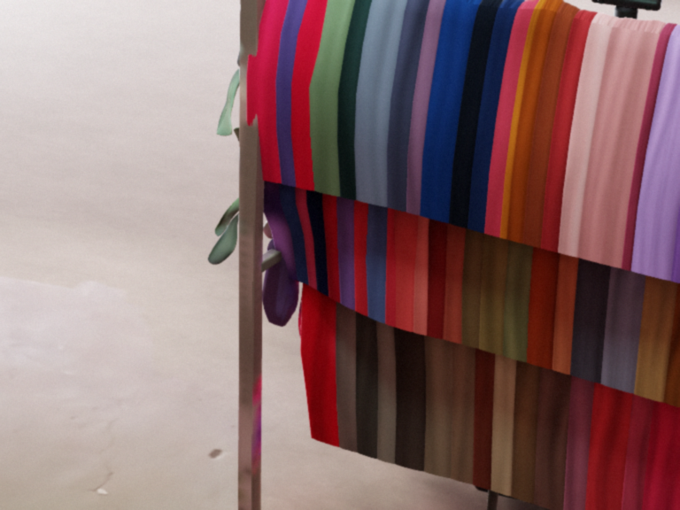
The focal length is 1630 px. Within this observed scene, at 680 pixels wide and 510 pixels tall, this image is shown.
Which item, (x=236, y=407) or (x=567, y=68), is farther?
(x=236, y=407)

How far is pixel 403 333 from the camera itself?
3.744 m

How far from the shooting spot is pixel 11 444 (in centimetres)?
480.6

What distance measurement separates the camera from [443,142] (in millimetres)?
3367

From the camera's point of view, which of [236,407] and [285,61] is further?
[236,407]

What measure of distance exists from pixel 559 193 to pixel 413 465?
92.3 centimetres

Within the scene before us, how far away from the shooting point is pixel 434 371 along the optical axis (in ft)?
12.313

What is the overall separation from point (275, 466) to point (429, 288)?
4.374 feet

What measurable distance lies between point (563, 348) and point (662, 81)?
26.07 inches

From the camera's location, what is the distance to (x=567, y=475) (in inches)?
145.28

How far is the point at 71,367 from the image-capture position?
525.6 cm

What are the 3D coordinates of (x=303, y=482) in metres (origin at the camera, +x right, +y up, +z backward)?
(-0.105, -0.650, -4.675)

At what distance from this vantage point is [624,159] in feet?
10.440

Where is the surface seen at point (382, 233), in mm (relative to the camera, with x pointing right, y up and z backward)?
(94, 48, -3593)

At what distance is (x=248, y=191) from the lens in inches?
142.30

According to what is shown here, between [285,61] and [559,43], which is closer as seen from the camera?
[559,43]

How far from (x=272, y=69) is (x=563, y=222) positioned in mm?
702
